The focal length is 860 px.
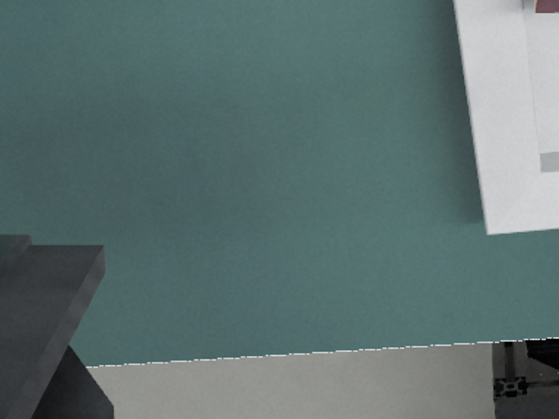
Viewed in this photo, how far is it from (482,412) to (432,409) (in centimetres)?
6.9

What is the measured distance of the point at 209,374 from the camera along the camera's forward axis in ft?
4.249

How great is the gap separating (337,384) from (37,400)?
122.1 cm

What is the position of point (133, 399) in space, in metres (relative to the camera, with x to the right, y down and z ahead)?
(-0.229, 0.298, 1.347)

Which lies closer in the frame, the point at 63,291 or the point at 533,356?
the point at 63,291

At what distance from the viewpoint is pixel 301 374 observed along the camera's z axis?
1.260 m

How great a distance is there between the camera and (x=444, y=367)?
1204 mm

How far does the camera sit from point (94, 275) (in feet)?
0.266

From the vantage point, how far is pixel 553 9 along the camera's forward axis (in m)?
0.202

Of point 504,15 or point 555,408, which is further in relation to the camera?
point 555,408

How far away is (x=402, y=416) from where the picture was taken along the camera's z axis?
1254 millimetres

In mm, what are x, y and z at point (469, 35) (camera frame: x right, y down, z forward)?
(49, -45, 224)

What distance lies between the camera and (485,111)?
0.231 meters

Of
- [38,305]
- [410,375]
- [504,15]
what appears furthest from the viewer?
[410,375]

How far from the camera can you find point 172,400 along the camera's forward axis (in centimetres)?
133.1

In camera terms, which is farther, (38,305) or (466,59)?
(466,59)

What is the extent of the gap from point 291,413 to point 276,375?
7.0 centimetres

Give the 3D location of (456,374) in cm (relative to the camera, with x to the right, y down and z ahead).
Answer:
(24.8, 23.1, 120.5)

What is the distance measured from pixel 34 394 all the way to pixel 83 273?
0.019 m

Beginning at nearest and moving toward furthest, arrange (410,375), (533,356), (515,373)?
(515,373) → (533,356) → (410,375)

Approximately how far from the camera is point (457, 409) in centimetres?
122.9

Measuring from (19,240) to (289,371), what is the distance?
3.943 feet
